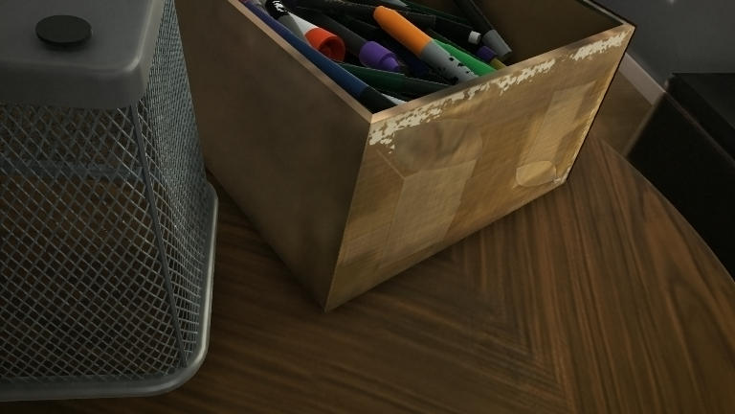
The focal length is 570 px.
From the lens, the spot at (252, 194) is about 28 centimetres away.
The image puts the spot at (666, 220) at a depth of 37 centimetres.
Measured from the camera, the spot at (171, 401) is 23 centimetres away.
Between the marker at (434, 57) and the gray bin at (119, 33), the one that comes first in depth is the gray bin.
